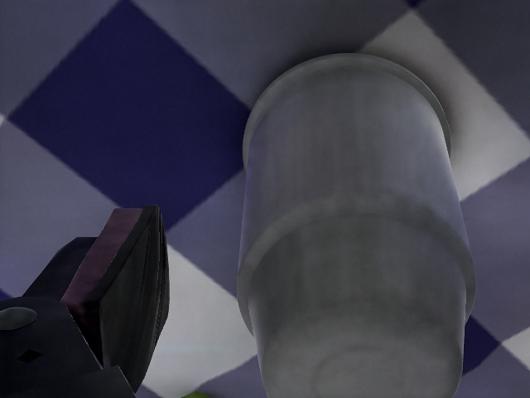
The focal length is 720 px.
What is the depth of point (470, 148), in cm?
16.1
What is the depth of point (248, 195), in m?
0.13
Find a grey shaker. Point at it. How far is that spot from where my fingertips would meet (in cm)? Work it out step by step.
Where the fingertips would meet: pixel (362, 238), depth ≈ 13.5 cm
Grey shaker: pixel (369, 314), depth ≈ 9.5 cm
Ahead = object depth - fingertip depth = 9.5 - 13.5 = -4.0 cm
Right of the fingertips ≈ -0.2 cm
Down from the fingertips ≈ 0.8 cm
Distance = √(ahead² + right² + down²) = √((-4.0)² + (-0.2)² + 0.8²) = 4.1 cm
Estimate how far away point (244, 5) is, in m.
0.14
